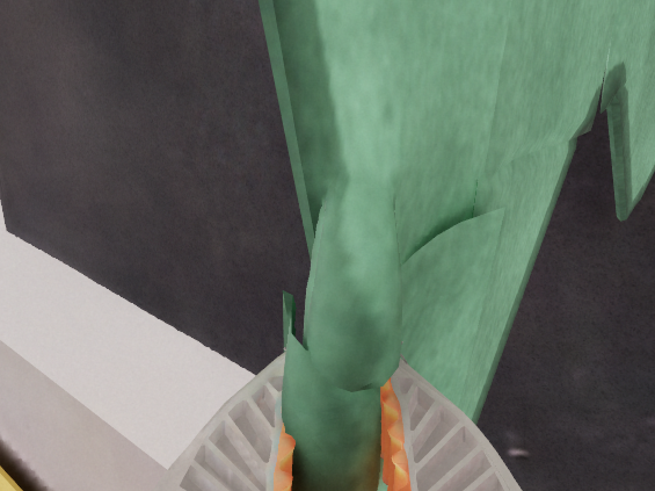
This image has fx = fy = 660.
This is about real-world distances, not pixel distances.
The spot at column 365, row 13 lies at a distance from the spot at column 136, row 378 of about 848 mm.
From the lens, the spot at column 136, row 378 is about 874 mm away.
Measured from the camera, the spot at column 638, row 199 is 282 mm away.
